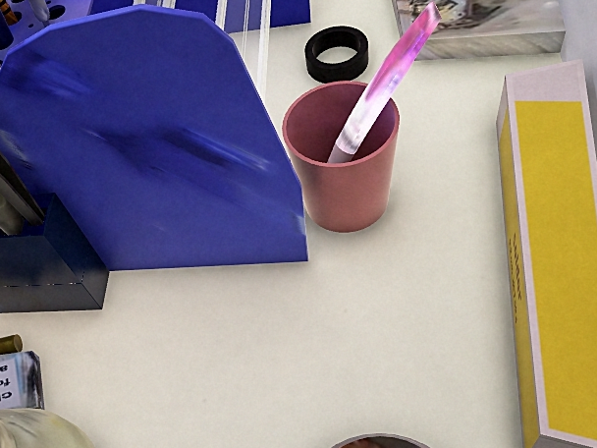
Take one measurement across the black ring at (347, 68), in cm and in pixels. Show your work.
Actual size: about 3.9 cm
Edge pixels: (305, 58), (368, 50)
Size in pixels = sqrt((368 - 305)^2 + (58 - 50)^2) = 64 px
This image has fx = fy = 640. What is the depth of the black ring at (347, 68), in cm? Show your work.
Distance = focal length * actual size / size in pixels = 640 * 3.9 / 64 = 39.0 cm
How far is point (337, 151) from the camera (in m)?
0.328
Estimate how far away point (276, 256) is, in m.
0.342
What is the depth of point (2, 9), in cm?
36.2
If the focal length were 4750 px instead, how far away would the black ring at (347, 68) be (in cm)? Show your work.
Distance = focal length * actual size / size in pixels = 4750 * 3.9 / 64 = 289.5 cm
